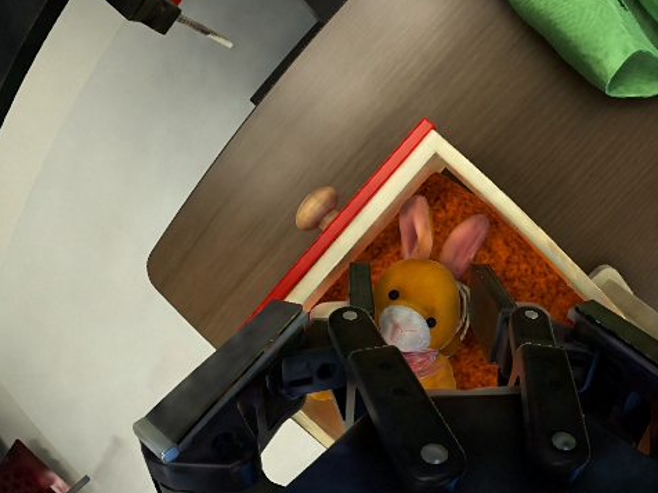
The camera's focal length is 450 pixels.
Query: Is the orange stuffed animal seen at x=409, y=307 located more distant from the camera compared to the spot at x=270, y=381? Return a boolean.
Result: True
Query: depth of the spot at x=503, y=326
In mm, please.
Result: 131 mm.
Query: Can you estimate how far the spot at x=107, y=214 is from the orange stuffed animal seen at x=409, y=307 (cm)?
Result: 115.1 cm.
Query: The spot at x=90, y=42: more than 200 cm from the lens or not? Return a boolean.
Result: False
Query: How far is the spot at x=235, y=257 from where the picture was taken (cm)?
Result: 26.0 cm.
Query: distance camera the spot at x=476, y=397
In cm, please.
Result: 9.5 cm.
